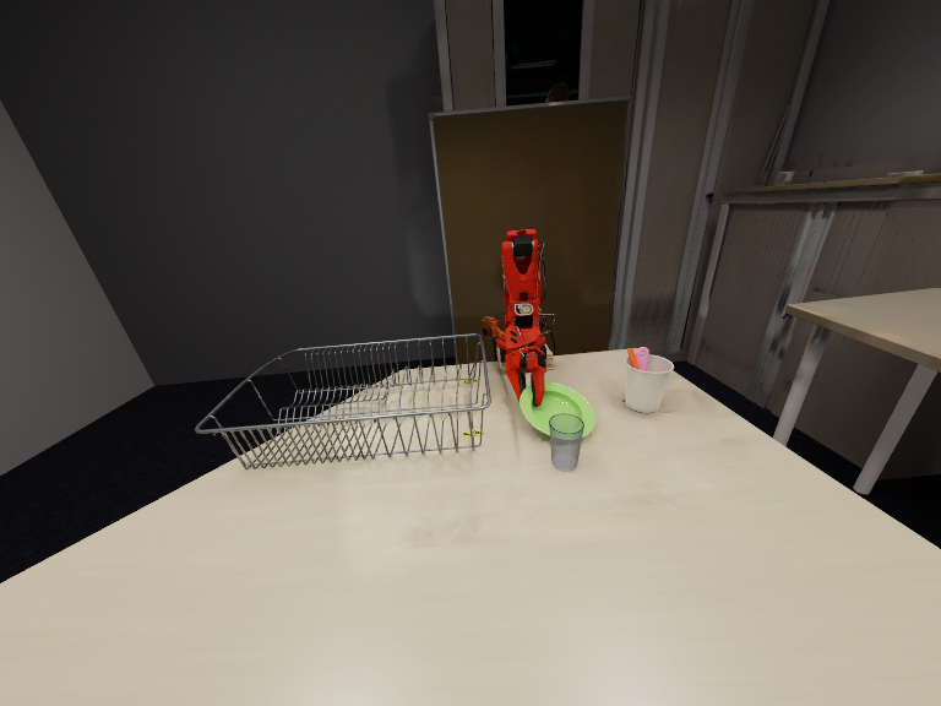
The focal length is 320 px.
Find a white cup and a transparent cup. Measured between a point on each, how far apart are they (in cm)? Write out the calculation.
White cup: pixel (646, 392), depth ≈ 53.0 cm
Transparent cup: pixel (569, 450), depth ≈ 42.6 cm
Offset across the image ≈ 17.1 cm
Depth offset = 53.0 - 42.6 = 10.4 cm
Straight-line distance = √(offset across the image² + depth offset²) = √(17.1² + 10.4²) = 20.0 cm
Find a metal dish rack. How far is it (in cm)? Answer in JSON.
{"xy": [404, 414], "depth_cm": 43.7}
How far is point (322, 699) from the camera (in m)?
0.25
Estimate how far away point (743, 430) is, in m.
0.49
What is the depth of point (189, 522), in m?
0.42
